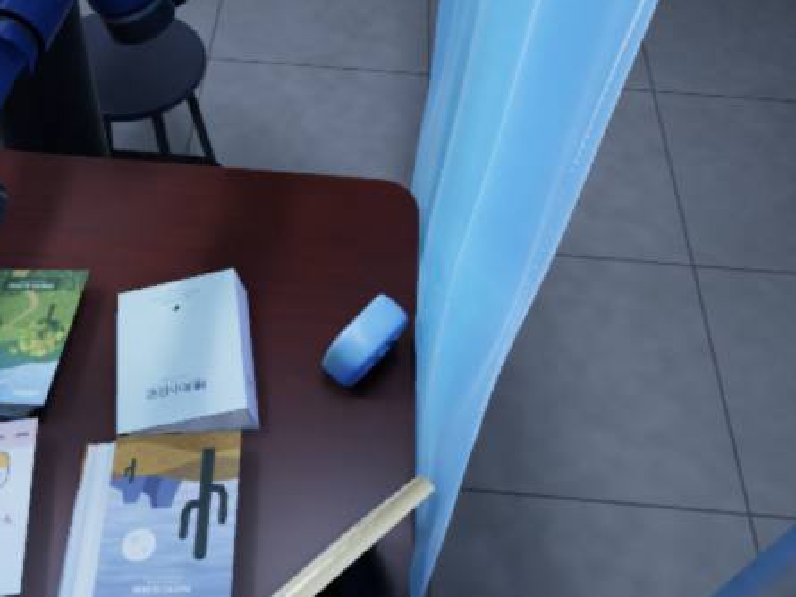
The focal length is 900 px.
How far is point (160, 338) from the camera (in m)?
0.984
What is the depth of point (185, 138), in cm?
226.8
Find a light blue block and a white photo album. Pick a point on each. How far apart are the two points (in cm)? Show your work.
Light blue block: pixel (356, 344), depth ≈ 91.2 cm
White photo album: pixel (176, 338), depth ≈ 97.9 cm
Difference across the image ≈ 19.1 cm
Depth difference = 97.9 − 91.2 = 6.7 cm
Straight-line distance = √(difference across the image² + depth difference²) = √(19.1² + 6.7²) = 20.2 cm
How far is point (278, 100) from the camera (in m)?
2.361
